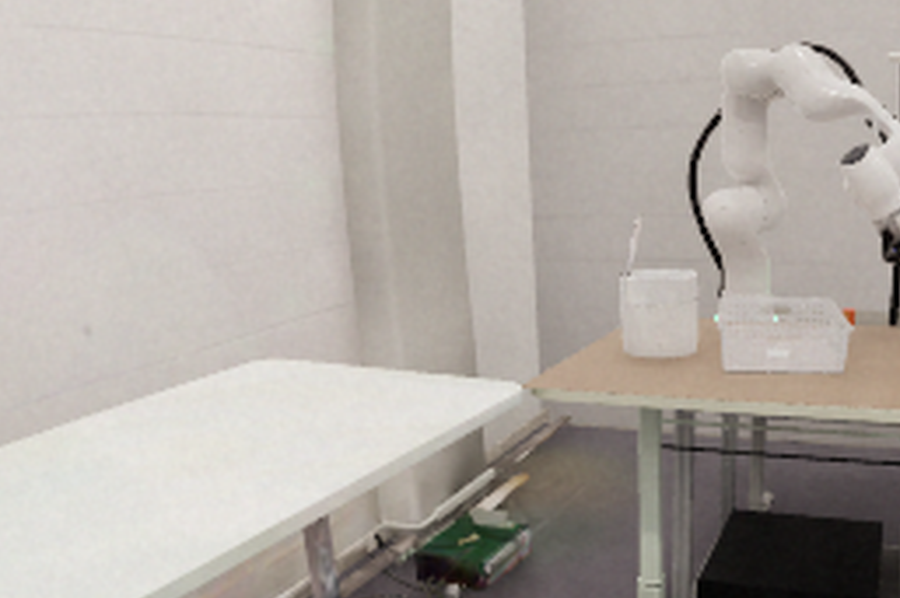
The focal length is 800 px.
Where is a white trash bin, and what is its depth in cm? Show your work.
Position in the image: (670, 312)
Endpoints: (619, 285), (696, 285)
Span in pixels = 696 - 619 = 77 px
Physical span ≈ 12.9 cm
Depth = focal length · physical span / span in pixels = 800 · 12.9 / 77 = 134.0 cm
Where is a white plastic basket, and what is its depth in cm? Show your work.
Position in the image: (744, 358)
Endpoints: (722, 335), (850, 335)
Span in pixels = 850 - 722 = 128 px
Physical span ≈ 20.0 cm
Depth = focal length · physical span / span in pixels = 800 · 20.0 / 128 = 125.0 cm
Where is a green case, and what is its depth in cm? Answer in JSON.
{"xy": [478, 568], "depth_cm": 233.8}
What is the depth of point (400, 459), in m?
0.922
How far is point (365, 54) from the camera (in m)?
2.282
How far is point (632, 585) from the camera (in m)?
2.357
